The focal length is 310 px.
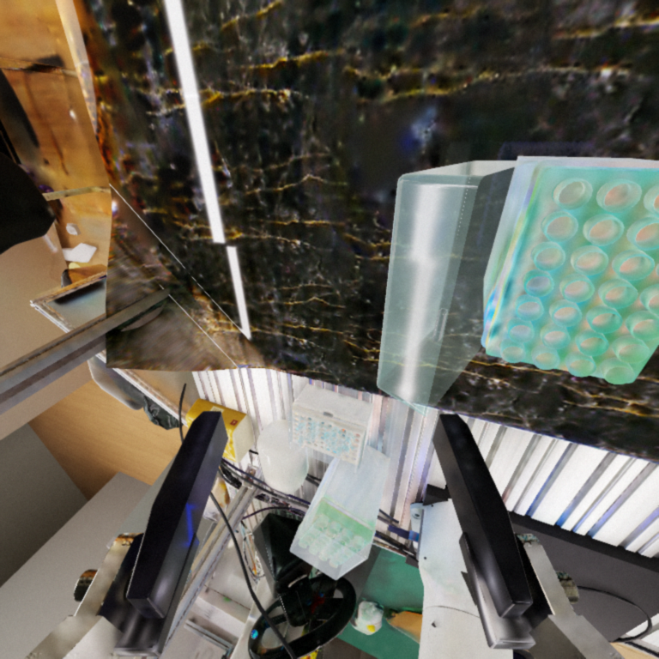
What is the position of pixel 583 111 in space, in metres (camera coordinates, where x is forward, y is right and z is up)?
(0.240, 0.194, 0.167)

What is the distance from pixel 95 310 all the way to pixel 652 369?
1.090 m

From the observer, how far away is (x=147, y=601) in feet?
0.234

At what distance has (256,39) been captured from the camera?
0.956ft

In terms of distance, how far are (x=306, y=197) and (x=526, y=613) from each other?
358 mm

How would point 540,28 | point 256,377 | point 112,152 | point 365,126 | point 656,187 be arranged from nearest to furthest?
point 656,187
point 540,28
point 365,126
point 112,152
point 256,377

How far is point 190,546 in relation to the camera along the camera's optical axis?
0.092m

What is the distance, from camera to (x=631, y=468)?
14.99 inches

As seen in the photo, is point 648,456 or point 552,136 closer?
point 552,136

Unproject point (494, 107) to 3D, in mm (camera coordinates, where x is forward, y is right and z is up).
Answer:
(257, 136, 182)

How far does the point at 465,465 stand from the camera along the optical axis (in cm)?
10.1

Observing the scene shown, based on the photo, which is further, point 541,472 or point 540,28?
point 541,472

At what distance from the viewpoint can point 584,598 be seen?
50.8 centimetres

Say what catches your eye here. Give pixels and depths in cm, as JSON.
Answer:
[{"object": "tall tip box", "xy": [338, 504], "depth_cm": 44.1}, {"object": "white bag", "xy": [374, 616], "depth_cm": 94.4}, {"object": "white tip box", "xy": [317, 419], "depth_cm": 45.0}]

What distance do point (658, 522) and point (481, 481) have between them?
53.2 centimetres

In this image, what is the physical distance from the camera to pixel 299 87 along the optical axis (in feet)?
0.982

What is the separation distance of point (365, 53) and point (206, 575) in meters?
0.813

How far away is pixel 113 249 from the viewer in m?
0.453
